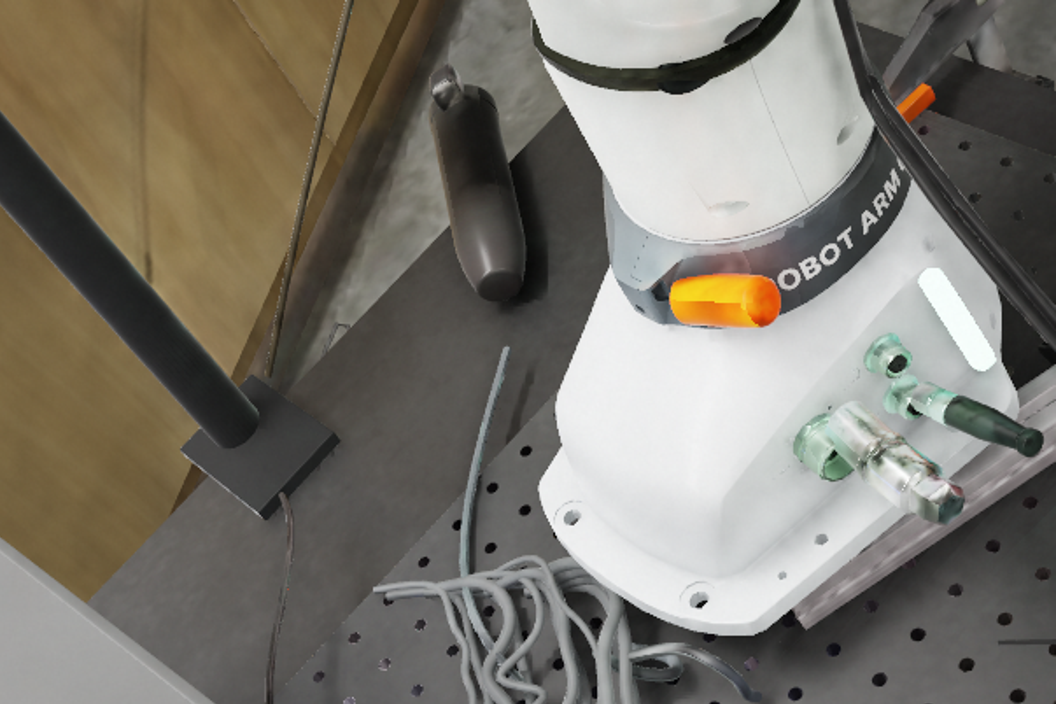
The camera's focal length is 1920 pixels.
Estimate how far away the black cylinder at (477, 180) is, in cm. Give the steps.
True size ≈ 3.9 cm
Endpoints: (443, 188), (511, 174)
Size in the image = sqrt((511 - 443)^2 + (188 - 174)^2) = 69 px
Distance from the camera = focal length * true size / size in the image = 1920 * 3.9 / 69 = 108.5 cm
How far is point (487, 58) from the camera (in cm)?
245.3
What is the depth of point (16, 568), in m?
0.60
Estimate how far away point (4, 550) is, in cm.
60.8
